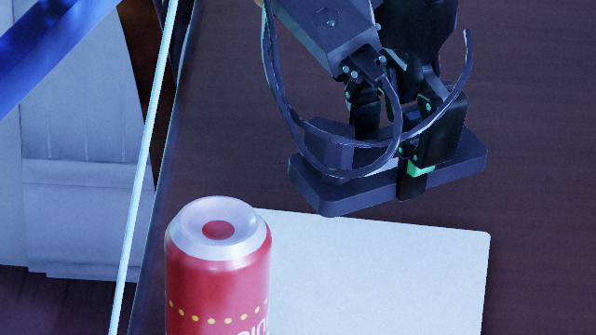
- camera to the red juice can near (223, 289) distance pls
(in feet) A rough figure will do.
- 4 feet.
- Next: the spot at pixel (269, 34) or the spot at pixel (139, 49), which is closer to the camera?
- The spot at pixel (269, 34).
- Which one is less deep in the scene, the spot at pixel (167, 291) or the spot at pixel (533, 94)?
- The spot at pixel (167, 291).
- depth of the spot at pixel (249, 135)
(in feet) A rough figure will do.
- 5 feet.
- Give me the depth of the spot at pixel (404, 307). (in feet) A rough figure will do.
- 5 feet.
- Work out how far the spot at pixel (542, 104) is from the camera's viewpoint. (in feet) A rough figure will do.
- 5 feet.
